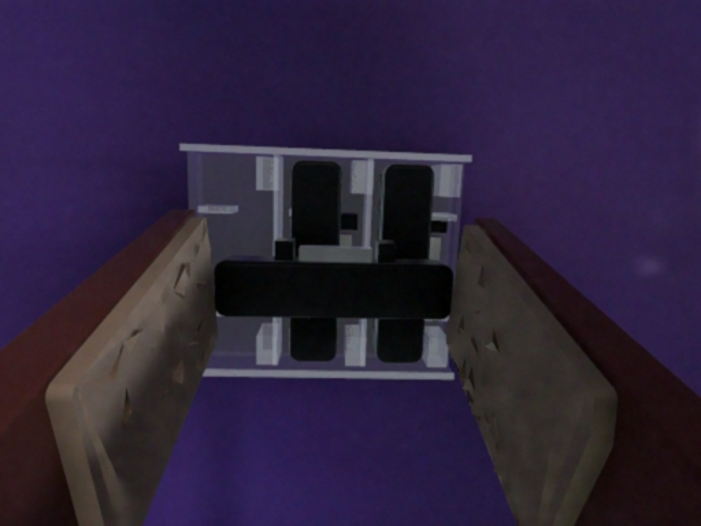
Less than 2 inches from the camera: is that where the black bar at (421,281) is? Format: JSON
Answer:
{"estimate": false}
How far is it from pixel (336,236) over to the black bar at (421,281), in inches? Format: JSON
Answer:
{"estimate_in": 0.8}
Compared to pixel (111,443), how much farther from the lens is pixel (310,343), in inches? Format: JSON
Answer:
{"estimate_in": 1.9}
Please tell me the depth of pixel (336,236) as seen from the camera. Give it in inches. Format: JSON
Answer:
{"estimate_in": 3.3}
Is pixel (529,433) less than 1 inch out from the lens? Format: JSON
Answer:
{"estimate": false}
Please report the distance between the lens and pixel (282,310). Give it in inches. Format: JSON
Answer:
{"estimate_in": 2.8}
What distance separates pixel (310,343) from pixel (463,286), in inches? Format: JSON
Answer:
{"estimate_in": 1.3}
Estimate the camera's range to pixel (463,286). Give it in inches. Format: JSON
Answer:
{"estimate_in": 2.7}
